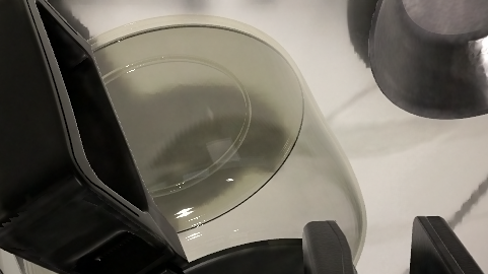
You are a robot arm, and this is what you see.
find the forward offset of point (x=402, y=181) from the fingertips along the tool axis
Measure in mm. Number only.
237
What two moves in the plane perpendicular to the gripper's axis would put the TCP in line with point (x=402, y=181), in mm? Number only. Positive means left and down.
(-63, 66)
